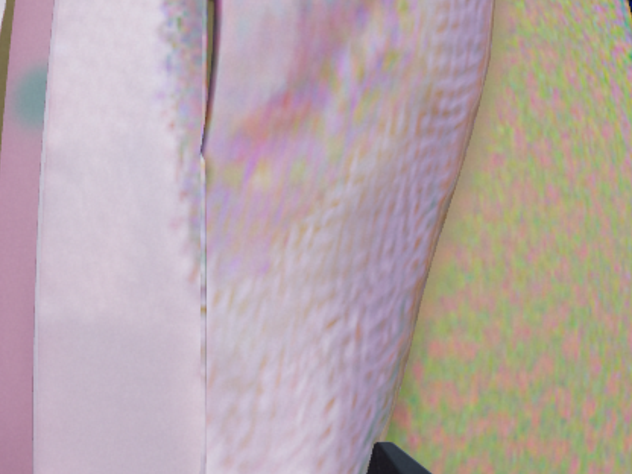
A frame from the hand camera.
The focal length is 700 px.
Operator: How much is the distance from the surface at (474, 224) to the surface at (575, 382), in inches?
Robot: 2.2 inches.
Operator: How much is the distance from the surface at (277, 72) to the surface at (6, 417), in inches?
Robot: 4.1 inches.
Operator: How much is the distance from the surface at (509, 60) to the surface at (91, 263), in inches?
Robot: 5.8 inches.
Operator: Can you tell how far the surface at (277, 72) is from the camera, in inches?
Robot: 6.6 inches.
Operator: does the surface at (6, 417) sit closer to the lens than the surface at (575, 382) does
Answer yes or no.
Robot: Yes.
